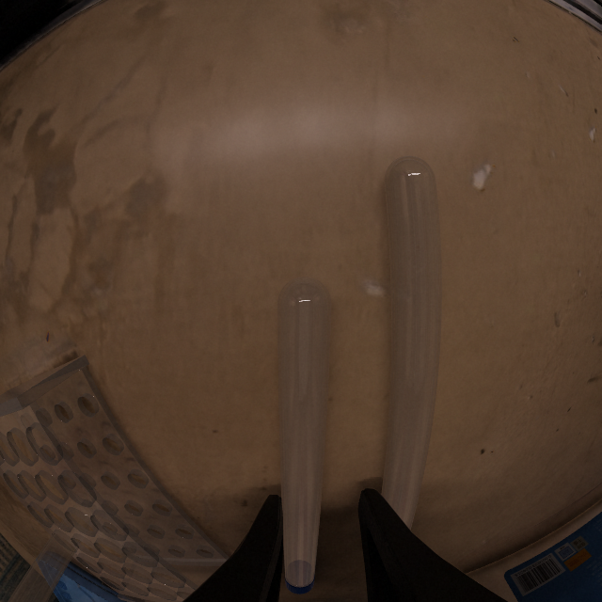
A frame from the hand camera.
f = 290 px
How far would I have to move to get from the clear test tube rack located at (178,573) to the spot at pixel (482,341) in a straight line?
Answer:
around 146 millimeters
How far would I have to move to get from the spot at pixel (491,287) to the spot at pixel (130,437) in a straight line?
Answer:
around 144 millimeters
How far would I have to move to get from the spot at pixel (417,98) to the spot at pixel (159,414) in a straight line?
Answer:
around 137 millimeters
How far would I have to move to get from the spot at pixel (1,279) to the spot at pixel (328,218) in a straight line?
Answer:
around 142 millimeters
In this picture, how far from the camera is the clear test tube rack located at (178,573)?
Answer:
around 74 millimeters
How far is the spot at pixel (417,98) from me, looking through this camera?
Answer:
around 71 millimeters
